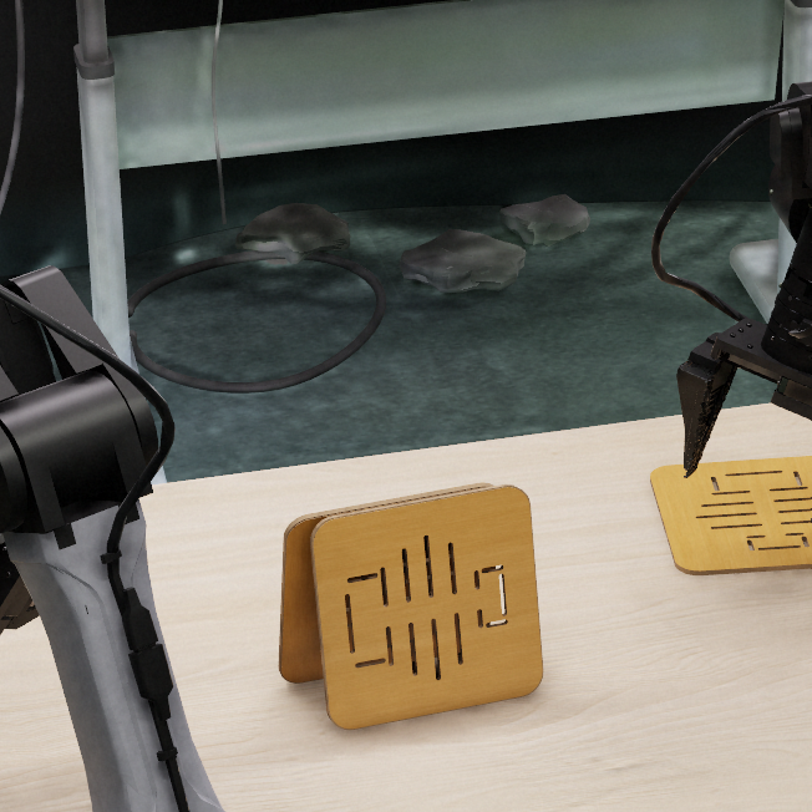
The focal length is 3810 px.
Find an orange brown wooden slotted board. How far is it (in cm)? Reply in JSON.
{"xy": [480, 542], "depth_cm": 234.8}
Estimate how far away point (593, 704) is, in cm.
237.5
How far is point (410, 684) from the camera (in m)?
2.366
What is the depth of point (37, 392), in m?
1.954
